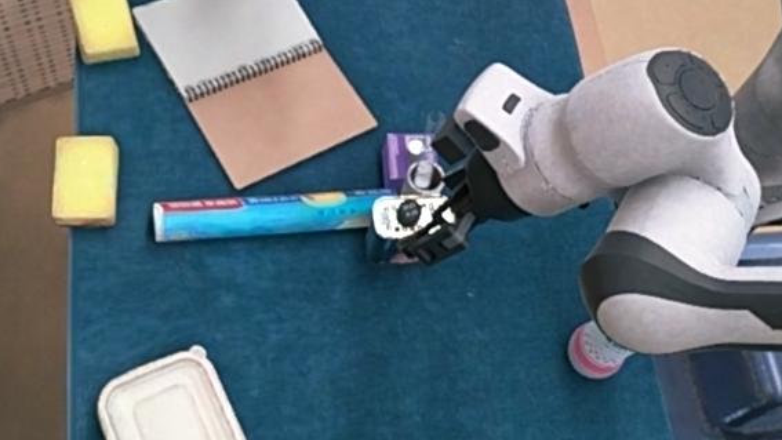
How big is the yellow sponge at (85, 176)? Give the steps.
Physical size ≈ 11.4 cm
Edges: (83, 227), (88, 136)
Size in the image = √((88 - 83)² + (227 - 136)²) = 91 px
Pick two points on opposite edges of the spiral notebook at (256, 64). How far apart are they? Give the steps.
Physical size ≈ 21.2 cm
Edges: (187, 107), (314, 30)
Size in the image = √((314 - 187)² + (107 - 30)²) = 149 px
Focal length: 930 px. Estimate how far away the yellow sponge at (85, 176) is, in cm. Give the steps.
Depth = focal length · physical size / size in the image = 930 · 11.4 / 91 = 116.5 cm
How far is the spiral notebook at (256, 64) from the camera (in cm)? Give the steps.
Depth = focal length · physical size / size in the image = 930 · 21.2 / 149 = 132.3 cm
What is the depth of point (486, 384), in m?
1.14
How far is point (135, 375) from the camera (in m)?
1.00
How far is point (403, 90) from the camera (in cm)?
131.1
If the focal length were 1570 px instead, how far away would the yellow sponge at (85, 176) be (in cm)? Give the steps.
Depth = focal length · physical size / size in the image = 1570 · 11.4 / 91 = 196.7 cm
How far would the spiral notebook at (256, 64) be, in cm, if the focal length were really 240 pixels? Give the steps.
Depth = focal length · physical size / size in the image = 240 · 21.2 / 149 = 34.1 cm
